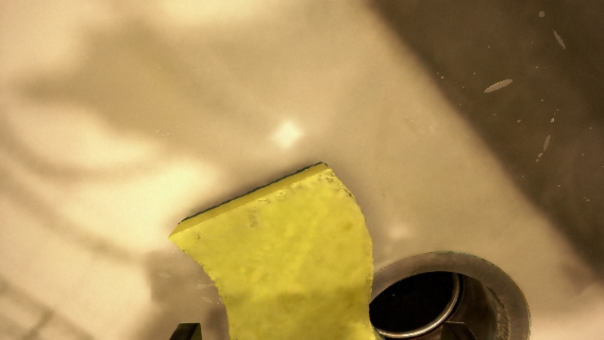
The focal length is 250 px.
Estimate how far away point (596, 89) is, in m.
0.11
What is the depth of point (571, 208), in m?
0.13
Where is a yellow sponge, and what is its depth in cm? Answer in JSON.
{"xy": [304, 232], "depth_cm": 10.3}
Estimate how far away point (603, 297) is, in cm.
13.8
